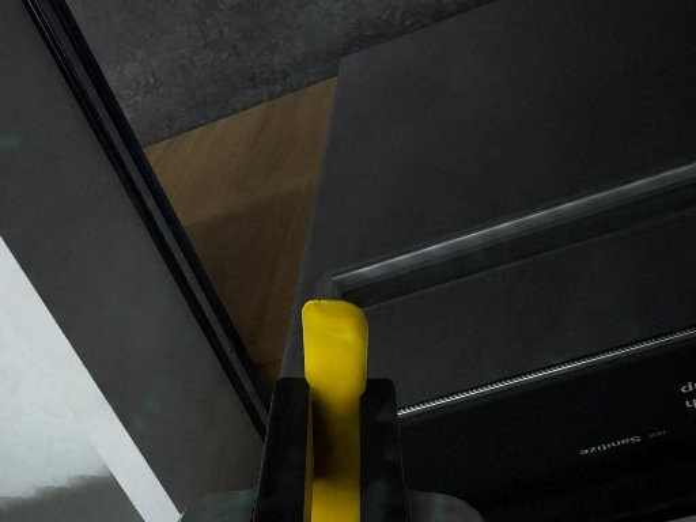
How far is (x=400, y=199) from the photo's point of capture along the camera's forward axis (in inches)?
15.15

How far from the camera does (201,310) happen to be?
31.3 cm

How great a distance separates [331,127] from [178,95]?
1.606 feet

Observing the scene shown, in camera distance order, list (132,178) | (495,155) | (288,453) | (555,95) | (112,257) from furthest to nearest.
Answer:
(555,95)
(495,155)
(132,178)
(112,257)
(288,453)

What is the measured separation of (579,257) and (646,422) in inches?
2.63

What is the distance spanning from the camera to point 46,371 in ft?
0.738

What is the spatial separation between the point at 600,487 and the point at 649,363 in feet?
0.155

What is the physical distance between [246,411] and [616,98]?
254mm

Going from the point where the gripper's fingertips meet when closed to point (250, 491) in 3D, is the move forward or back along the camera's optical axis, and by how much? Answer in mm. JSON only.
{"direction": "back", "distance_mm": 27}

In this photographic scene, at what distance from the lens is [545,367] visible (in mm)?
218

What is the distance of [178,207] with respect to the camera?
65.0cm

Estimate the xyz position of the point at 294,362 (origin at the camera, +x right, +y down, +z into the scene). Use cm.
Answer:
(-2.0, 3.7, 27.5)

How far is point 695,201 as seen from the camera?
0.304 metres

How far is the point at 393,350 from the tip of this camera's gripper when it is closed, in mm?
115

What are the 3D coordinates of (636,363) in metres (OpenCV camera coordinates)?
(0.083, 0.030, 0.215)

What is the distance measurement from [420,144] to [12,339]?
251 millimetres

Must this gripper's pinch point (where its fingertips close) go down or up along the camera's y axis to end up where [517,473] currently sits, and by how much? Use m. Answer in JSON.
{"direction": "down", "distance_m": 0.036}

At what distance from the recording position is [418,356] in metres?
0.248

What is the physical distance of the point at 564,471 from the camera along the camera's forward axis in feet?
0.764

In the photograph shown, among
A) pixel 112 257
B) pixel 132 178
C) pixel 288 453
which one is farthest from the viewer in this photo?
pixel 132 178

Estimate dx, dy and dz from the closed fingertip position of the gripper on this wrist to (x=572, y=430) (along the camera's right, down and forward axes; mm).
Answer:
(70, 21, 81)

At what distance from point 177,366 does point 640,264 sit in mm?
171

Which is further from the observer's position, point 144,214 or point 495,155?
point 495,155

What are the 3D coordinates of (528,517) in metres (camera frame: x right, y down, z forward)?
(0.058, 0.083, 0.242)

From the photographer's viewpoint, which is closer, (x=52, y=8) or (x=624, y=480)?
(x=624, y=480)

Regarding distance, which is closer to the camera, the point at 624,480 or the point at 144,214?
the point at 624,480

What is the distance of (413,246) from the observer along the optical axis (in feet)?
1.073
